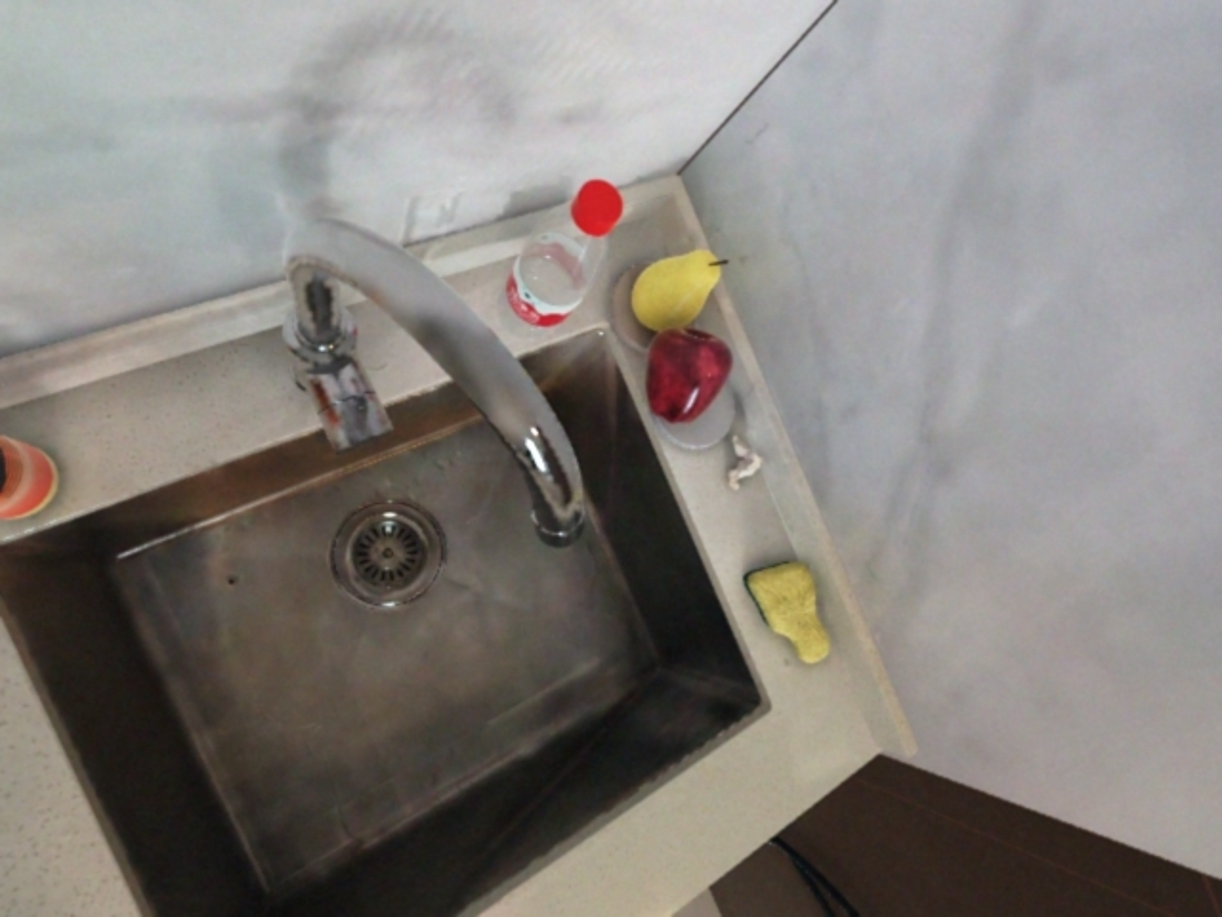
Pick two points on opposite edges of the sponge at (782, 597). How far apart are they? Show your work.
Physical size ≈ 9.6 cm
Edges: (774, 565), (798, 657)
Apparent size = √((798 − 774)² + (657 − 565)²) = 95 px
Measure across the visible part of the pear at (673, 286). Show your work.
Physical size ≈ 7.9 cm
Edges: (649, 327), (695, 250)
Apparent size = √((695 − 649)² + (327 − 250)²) = 90 px
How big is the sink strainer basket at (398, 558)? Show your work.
Physical size ≈ 7.4 cm
Edges: (362, 577), (412, 528)
Apparent size = √((412 − 362)² + (577 − 528)²) = 70 px
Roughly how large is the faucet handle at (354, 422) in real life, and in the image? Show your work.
Physical size ≈ 4.1 cm
Edges: (328, 435), (383, 410)
Apparent size = √((383 − 328)² + (435 − 410)²) = 60 px
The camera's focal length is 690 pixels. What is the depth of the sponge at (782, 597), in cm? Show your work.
Depth = focal length × physical size / apparent size = 690 × 9.6 / 95 = 69.7 cm
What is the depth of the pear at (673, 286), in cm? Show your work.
Depth = focal length × physical size / apparent size = 690 × 7.9 / 90 = 60.6 cm
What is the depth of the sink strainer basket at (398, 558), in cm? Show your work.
Depth = focal length × physical size / apparent size = 690 × 7.4 / 70 = 72.9 cm
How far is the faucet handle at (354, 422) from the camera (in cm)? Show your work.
Depth = focal length × physical size / apparent size = 690 × 4.1 / 60 = 47.1 cm
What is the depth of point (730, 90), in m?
0.516
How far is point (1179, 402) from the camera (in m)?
0.361
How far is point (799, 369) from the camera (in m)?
0.604
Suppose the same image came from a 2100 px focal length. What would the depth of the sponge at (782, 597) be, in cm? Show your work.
Depth = focal length × physical size / apparent size = 2100 × 9.6 / 95 = 212.2 cm
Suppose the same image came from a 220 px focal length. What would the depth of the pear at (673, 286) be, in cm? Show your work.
Depth = focal length × physical size / apparent size = 220 × 7.9 / 90 = 19.3 cm
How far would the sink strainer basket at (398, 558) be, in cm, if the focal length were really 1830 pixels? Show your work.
Depth = focal length × physical size / apparent size = 1830 × 7.4 / 70 = 193.5 cm
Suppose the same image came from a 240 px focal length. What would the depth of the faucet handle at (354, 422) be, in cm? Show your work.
Depth = focal length × physical size / apparent size = 240 × 4.1 / 60 = 16.4 cm
